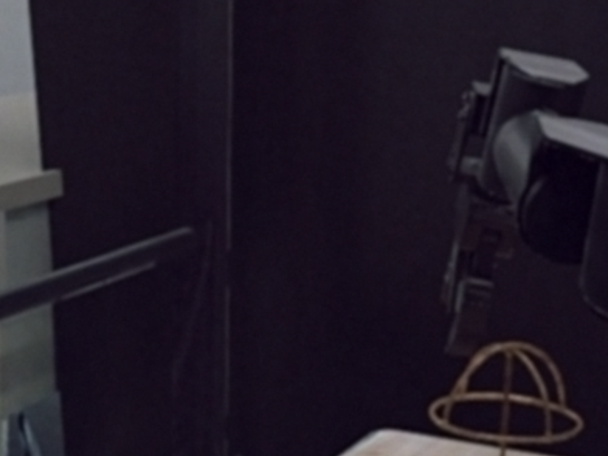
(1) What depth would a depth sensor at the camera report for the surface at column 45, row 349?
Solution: roughly 3.13 m
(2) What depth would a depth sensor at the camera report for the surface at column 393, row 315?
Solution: roughly 3.06 m
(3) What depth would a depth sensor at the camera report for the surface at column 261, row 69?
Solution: roughly 3.23 m
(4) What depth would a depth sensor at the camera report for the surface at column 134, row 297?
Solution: roughly 3.25 m
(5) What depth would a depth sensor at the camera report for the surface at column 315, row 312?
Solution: roughly 3.20 m
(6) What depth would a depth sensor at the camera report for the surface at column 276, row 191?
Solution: roughly 3.24 m
